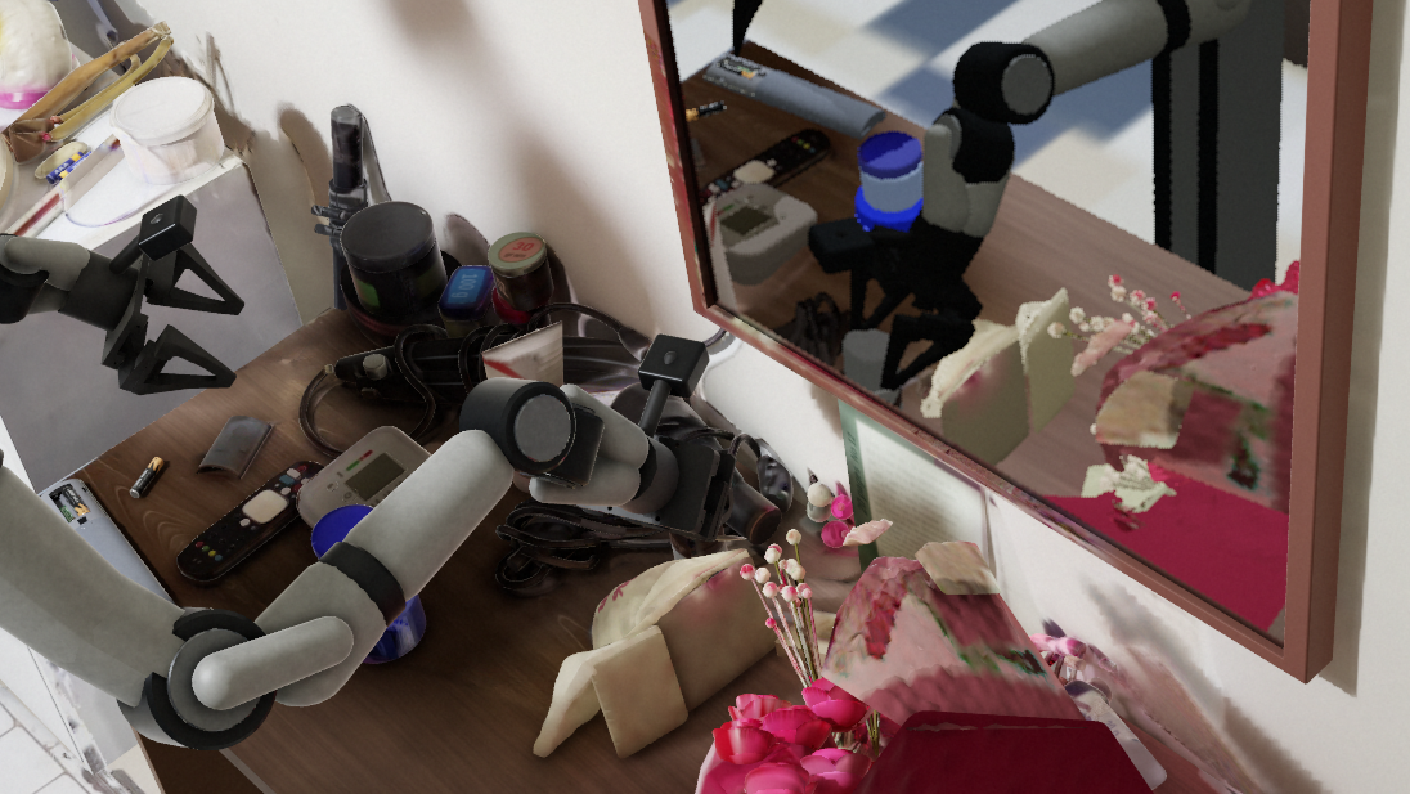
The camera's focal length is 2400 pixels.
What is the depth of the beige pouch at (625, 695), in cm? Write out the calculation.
Actual span ~ 11.0 cm
Opposite edges: (541, 727), (676, 677)
Span in the image = sqrt((676 - 541)**2 + (727 - 677)**2) = 144 px
Depth = focal length * actual span / span in the image = 2400 * 11.0 / 144 = 183.3 cm
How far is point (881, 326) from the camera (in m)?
1.739
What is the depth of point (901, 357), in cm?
174.2
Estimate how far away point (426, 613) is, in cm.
198.4
